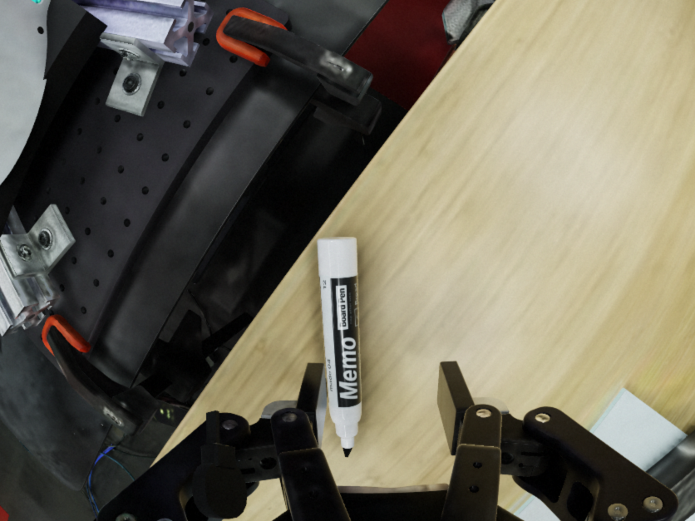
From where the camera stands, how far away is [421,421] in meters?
0.205

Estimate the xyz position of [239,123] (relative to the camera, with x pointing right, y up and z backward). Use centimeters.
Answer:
(-7.0, 8.6, -24.2)

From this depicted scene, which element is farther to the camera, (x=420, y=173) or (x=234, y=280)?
(x=234, y=280)

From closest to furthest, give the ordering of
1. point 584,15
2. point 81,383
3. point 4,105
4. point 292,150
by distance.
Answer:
point 4,105 < point 584,15 < point 81,383 < point 292,150

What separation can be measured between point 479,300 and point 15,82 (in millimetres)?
275

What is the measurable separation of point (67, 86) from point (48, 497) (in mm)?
1768

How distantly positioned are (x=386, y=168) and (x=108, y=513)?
0.580 feet

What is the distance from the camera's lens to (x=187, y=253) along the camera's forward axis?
253 millimetres

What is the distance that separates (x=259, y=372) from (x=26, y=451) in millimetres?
1668

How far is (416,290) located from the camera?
0.198 meters

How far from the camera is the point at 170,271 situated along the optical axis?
254 mm

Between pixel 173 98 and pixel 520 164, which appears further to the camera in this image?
pixel 173 98

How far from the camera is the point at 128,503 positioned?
78mm

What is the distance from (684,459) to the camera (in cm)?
17.8

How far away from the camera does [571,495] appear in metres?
0.092

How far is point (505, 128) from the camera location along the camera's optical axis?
18.6 centimetres

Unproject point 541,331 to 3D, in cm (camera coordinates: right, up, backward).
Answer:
(10.1, -4.0, -19.6)

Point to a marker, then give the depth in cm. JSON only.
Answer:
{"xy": [337, 259], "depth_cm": 17.9}
